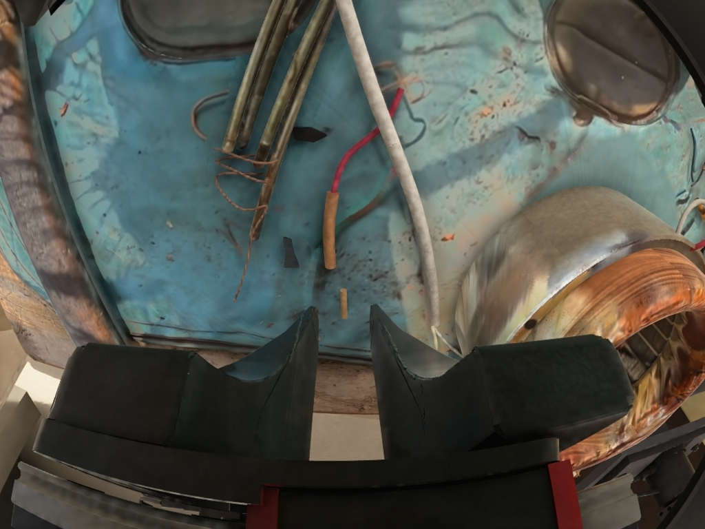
Which object, the black scrap at column 312, row 135 or point column 313, row 46, has more distance to the camera?
Answer:
Looks like the black scrap at column 312, row 135.
Which object, point column 244, row 254 or point column 618, row 211, has more distance to the camera?
Answer:
Looks like point column 244, row 254.
What depth does the camera see point column 245, row 197 at?
Answer:
About 133 millimetres.
How far into the scene is point column 496, row 180, counting from the camera?
Answer:
That's 131 millimetres.
From where this photo was taken, how far away is point column 59, row 48?
Answer:
Point column 59, row 48 sits about 93 millimetres away.
